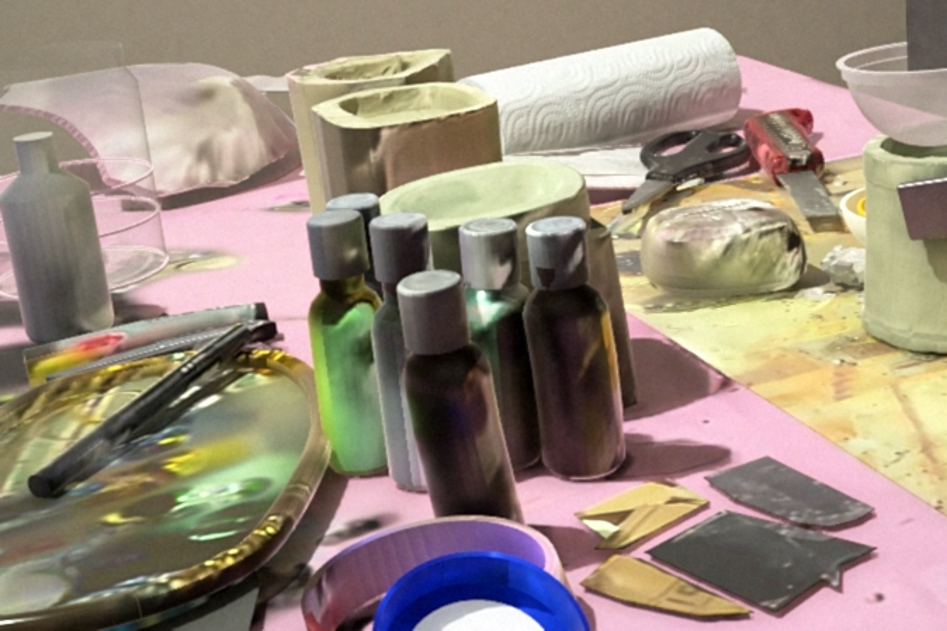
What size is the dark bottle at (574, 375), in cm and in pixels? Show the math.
Actual size ≈ 6.9 cm
Endpoints: (563, 289), (589, 479)
Size in pixels = sqrt((589 - 563)^2 + (479 - 289)^2) = 192 px
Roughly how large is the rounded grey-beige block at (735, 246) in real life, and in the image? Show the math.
Actual size ≈ 7.6 cm
Endpoints: (640, 254), (804, 241)
Size in pixels = sqrt((804 - 640)^2 + (254 - 241)^2) = 165 px
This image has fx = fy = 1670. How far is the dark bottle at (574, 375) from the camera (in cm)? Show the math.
Distance from the camera = focal length * actual size / size in pixels = 1670 * 6.9 / 192 = 60.0 cm
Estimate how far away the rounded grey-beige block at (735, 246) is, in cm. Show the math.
Distance from the camera = focal length * actual size / size in pixels = 1670 * 7.6 / 165 = 76.9 cm
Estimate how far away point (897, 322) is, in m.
0.669
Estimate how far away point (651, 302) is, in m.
0.758
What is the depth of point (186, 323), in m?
0.744
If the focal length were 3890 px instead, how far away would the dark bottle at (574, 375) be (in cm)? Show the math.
Distance from the camera = focal length * actual size / size in pixels = 3890 * 6.9 / 192 = 139.8 cm
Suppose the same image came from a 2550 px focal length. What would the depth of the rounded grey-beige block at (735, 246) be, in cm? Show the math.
Distance from the camera = focal length * actual size / size in pixels = 2550 * 7.6 / 165 = 117.5 cm
